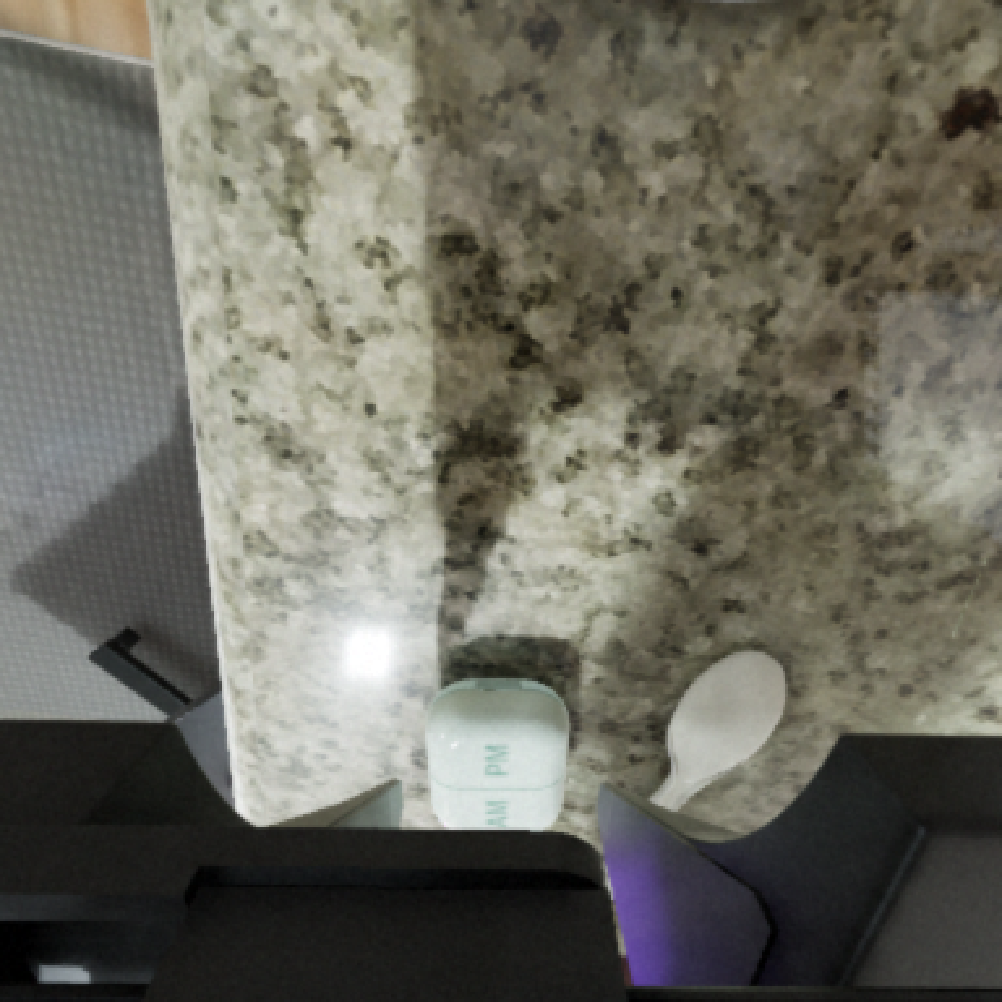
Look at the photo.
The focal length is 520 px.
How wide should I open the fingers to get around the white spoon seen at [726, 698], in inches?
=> 1.2 inches
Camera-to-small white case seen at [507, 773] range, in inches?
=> 6.3 inches
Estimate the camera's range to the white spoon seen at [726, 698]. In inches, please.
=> 6.4 inches
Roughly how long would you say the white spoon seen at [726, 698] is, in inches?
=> 2.0 inches
